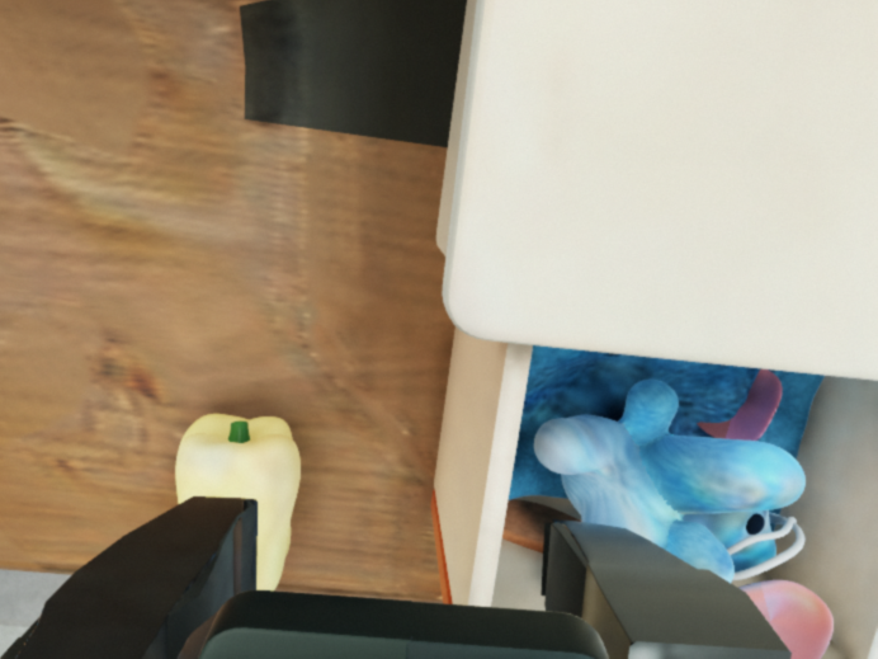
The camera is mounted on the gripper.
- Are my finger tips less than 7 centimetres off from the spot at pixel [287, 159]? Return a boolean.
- False
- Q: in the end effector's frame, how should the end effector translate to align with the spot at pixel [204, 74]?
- 6.6 centimetres left, 10.5 centimetres up
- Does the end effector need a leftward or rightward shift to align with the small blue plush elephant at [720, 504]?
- Right
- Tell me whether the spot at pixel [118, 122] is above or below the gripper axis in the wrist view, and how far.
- 8.8 centimetres up
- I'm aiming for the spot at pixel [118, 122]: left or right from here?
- Left
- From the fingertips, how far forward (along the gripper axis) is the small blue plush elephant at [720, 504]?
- 3.5 centimetres
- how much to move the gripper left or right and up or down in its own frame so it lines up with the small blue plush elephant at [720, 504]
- 8.0 centimetres right, 1.2 centimetres down
